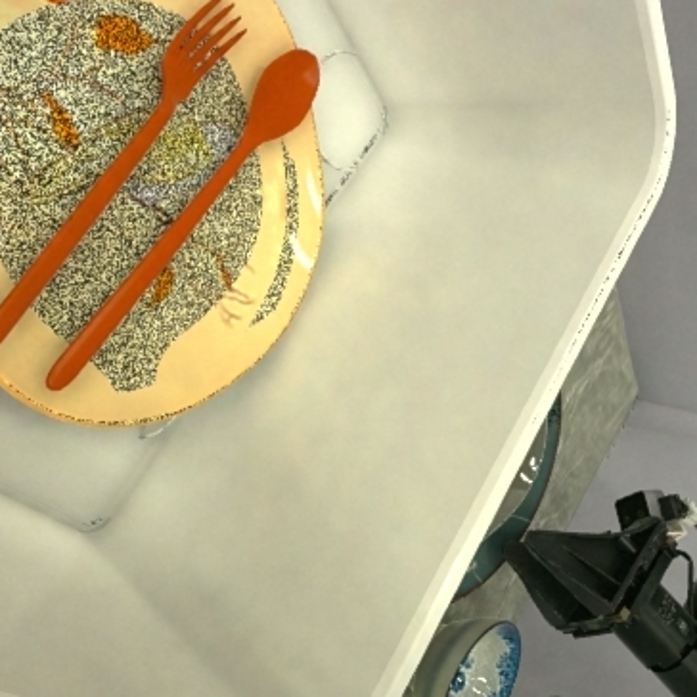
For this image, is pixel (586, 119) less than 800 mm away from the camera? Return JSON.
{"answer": true}
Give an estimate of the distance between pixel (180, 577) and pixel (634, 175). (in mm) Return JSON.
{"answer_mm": 293}
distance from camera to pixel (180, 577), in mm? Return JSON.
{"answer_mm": 313}
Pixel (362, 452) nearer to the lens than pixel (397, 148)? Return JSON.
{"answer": true}
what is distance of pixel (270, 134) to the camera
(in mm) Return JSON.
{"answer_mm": 332}
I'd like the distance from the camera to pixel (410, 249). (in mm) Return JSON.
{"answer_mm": 371}
